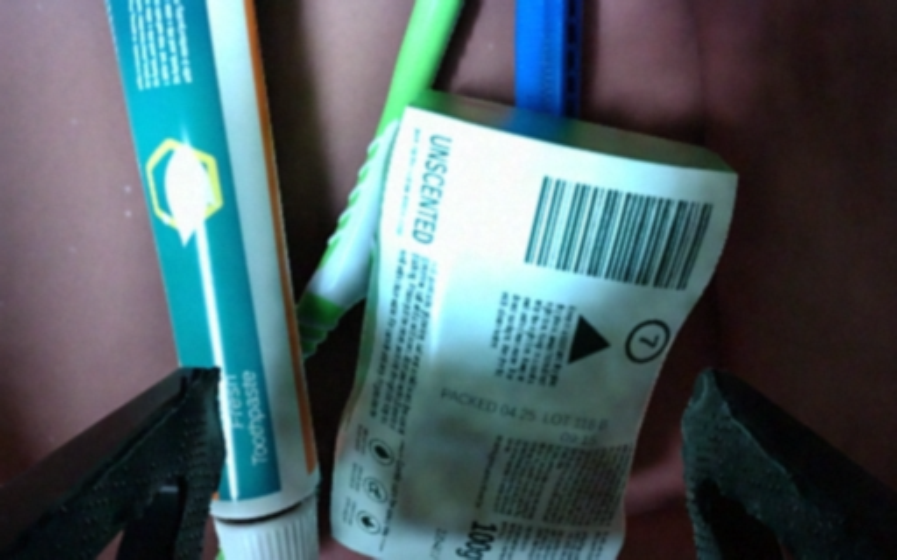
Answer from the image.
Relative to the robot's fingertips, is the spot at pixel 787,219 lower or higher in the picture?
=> Higher
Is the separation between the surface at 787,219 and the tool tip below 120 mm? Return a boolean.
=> True
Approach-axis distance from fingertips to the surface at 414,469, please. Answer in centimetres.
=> 0.7 cm
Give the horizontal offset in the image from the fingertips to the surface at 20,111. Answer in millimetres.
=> Left by 79 mm
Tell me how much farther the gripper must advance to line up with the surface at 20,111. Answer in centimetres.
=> 5.0 cm
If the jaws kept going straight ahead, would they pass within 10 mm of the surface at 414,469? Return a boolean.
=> False
